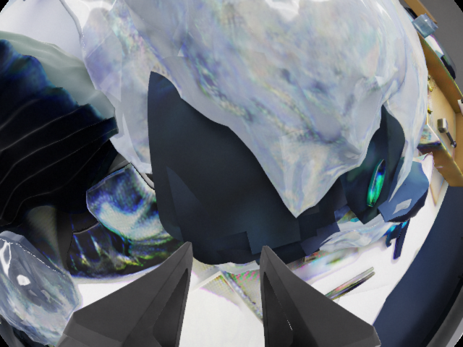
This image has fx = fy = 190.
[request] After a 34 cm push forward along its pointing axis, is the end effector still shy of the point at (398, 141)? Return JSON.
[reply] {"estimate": false}
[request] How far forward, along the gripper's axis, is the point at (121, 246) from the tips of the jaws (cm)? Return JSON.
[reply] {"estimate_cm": 4.3}
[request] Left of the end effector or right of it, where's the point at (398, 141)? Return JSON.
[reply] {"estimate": "right"}
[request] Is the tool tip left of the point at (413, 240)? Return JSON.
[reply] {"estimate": true}
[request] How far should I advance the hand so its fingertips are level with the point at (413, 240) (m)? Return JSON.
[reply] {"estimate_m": 0.097}
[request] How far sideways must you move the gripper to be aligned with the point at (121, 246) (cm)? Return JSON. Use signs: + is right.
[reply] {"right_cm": -10.9}
